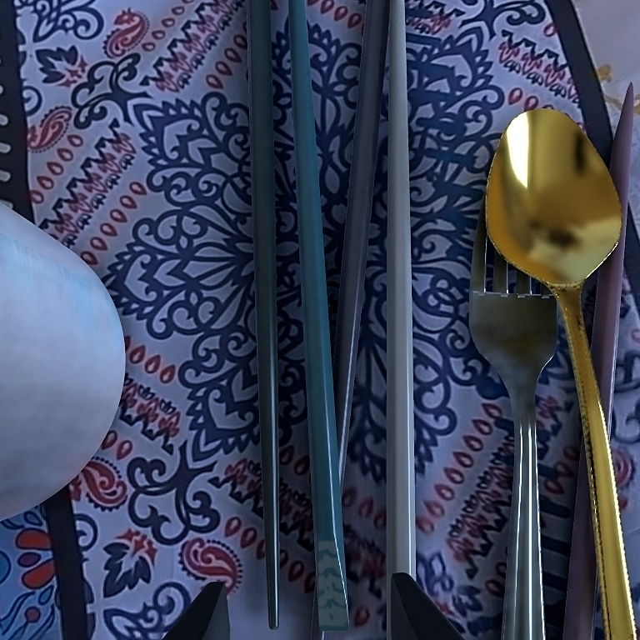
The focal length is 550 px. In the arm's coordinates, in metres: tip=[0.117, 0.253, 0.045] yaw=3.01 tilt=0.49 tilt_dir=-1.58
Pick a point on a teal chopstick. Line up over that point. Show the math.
Teal chopstick: at (329, 533)
Where the gripper would land: (319, 551)
Error right in the picture: about 0.002 m
Error up in the picture: about 0.004 m
Picture right, in the arm's axes = (cos(yaw), sin(yaw)) = (cos(3.01), sin(3.01)) = (-0.991, 0.131)
Picture up, in the arm's axes = (-sin(yaw), cos(yaw)) = (-0.131, -0.991)
Move = error right * picture right + error up * picture up = 0.002 * (-0.991, 0.131) + 0.004 * (-0.131, -0.991) = (-0.003, -0.004) m
New position = tip + move = (0.117, 0.253) + (-0.003, -0.004) = (0.114, 0.249) m
Distance to move = sqrt((-0.003)^2 + (-0.004)^2) = 0.005 m
Already lined up (within 0.02 m)? 0.005 < 0.02, so yes
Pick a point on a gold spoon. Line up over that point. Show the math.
Gold spoon: at (537, 224)
Where the gripper would land: (319, 551)
Error right in the picture: about 0.063 m
Error up in the picture: about 0.085 m
Picture right, in the arm's axes = (cos(yaw), sin(yaw)) = (cos(3.01), sin(3.01)) = (-0.991, 0.131)
Picture up, in the arm's axes = (-sin(yaw), cos(yaw)) = (-0.131, -0.991)
Move = error right * picture right + error up * picture up = 0.063 * (-0.991, 0.131) + 0.085 * (-0.131, -0.991) = (-0.074, -0.076) m
New position = tip + move = (0.117, 0.253) + (-0.074, -0.076) = (0.043, 0.177) m
Distance to move = sqrt((-0.074)^2 + (-0.076)^2) = 0.106 m
Already lined up (within 0.02 m)? 0.106 >= 0.02, so no
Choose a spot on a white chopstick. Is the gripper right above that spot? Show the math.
White chopstick: at (403, 328)
Where the gripper would land: (319, 551)
Error right in the picture: about 0.025 m
Error up in the picture: about 0.057 m
Picture right, in the arm's axes = (cos(yaw), sin(yaw)) = (cos(3.01), sin(3.01)) = (-0.991, 0.131)
Picture up, in the arm's axes = (-sin(yaw), cos(yaw)) = (-0.131, -0.991)
Move = error right * picture right + error up * picture up = 0.025 * (-0.991, 0.131) + 0.057 * (-0.131, -0.991) = (-0.032, -0.053) m
New position = tip + move = (0.117, 0.253) + (-0.032, -0.053) = (0.085, 0.200) m
Distance to move = sqrt((-0.032)^2 + (-0.053)^2) = 0.062 m
Lined up (within 0.02 m)? 0.062 >= 0.02, so no
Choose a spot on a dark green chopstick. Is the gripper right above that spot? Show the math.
Dark green chopstick: at (268, 296)
Where the gripper would land: (319, 551)
Error right in the picture: about -0.012 m
Error up in the picture: about 0.068 m
Picture right, in the arm's axes = (cos(yaw), sin(yaw)) = (cos(3.01), sin(3.01)) = (-0.991, 0.131)
Picture up, in the arm's axes = (-sin(yaw), cos(yaw)) = (-0.131, -0.991)
Move = error right * picture right + error up * picture up = -0.012 * (-0.991, 0.131) + 0.068 * (-0.131, -0.991) = (0.003, -0.069) m
New position = tip + move = (0.117, 0.253) + (0.003, -0.069) = (0.120, 0.184) m
Distance to move = sqrt(0.003^2 + (-0.069)^2) = 0.069 m
Lined up (within 0.02 m)? 0.069 >= 0.02, so no
